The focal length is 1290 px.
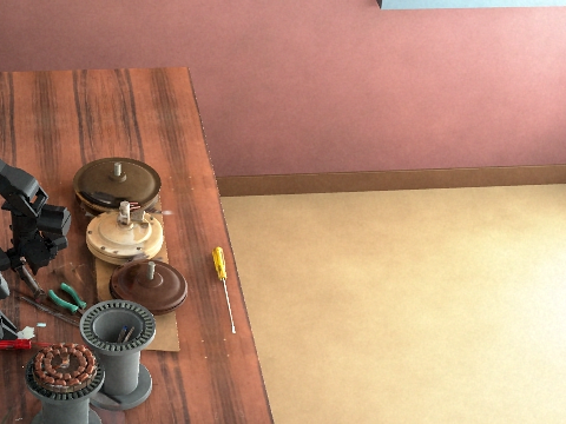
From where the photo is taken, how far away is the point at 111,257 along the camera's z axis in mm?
3053

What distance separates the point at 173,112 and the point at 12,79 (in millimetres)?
483

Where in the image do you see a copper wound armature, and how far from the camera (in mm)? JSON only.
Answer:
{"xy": [73, 370], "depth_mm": 2533}

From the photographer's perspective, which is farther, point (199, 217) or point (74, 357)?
point (199, 217)

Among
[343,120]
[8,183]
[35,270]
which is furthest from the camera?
[343,120]

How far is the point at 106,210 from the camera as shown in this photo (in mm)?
3189

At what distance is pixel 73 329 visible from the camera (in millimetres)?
2907

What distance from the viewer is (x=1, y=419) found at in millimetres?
2676

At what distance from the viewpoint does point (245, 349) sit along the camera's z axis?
2.90m

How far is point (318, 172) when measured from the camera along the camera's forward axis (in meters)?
4.62

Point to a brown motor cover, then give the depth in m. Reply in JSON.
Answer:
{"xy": [131, 284], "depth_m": 2.960}

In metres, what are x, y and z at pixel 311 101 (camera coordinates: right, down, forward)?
(0.098, -0.376, 4.419)

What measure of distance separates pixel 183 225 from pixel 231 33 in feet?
3.76

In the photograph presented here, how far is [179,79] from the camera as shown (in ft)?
12.35

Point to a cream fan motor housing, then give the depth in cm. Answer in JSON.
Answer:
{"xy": [125, 233], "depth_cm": 308.8}

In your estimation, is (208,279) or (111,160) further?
(111,160)

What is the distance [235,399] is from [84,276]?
522 mm

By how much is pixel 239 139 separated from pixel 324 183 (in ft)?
1.23

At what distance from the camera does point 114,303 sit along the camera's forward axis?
8.963 feet

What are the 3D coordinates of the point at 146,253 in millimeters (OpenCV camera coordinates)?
(-324, 99, 3071)
